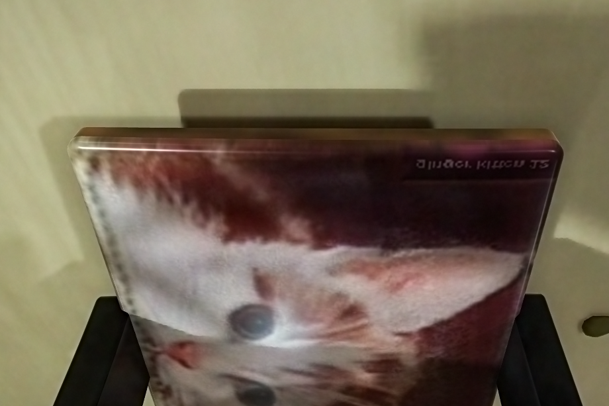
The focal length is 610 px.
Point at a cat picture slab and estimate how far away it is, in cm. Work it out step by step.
Position in the image: (384, 369)
Opposite edges: (117, 300), (522, 301)
Size in the image = sqrt((522 - 117)^2 + (301 - 300)^2) = 405 px
Real size: about 7.4 cm
Distance = focal length * real size / size in the image = 610 * 7.4 / 405 = 11.1 cm
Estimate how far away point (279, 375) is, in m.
0.125
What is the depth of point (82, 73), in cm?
11.1
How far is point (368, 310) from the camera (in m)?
0.112
